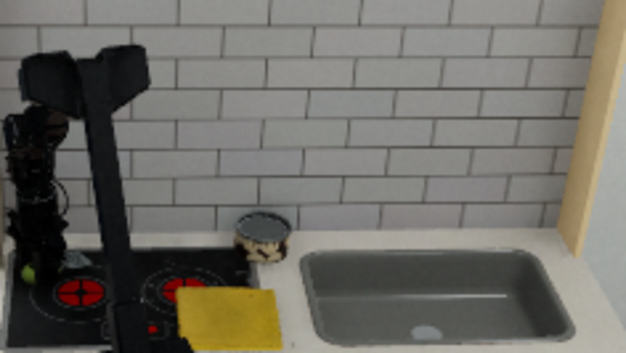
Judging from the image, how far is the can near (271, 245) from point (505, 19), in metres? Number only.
0.36

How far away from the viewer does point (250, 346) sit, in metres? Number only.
1.34

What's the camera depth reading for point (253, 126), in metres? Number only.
1.48

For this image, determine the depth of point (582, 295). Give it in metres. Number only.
1.48

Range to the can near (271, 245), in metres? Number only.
1.47

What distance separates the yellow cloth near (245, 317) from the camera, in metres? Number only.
1.38

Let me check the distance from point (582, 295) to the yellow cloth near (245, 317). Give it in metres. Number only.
0.39

